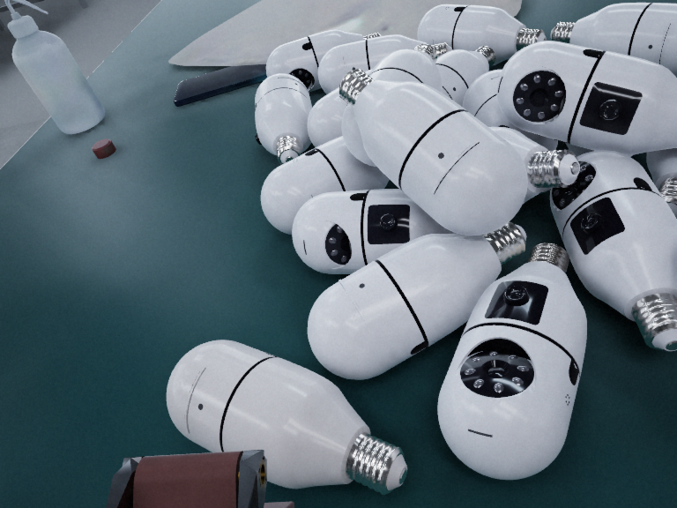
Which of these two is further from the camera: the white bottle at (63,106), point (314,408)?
The white bottle at (63,106)
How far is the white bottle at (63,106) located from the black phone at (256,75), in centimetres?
Approx. 28.3 centimetres
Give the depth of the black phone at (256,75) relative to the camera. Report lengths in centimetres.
Approx. 75.6 centimetres
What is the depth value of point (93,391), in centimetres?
Approx. 40.1 centimetres
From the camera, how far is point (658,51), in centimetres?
Approx. 47.7 centimetres
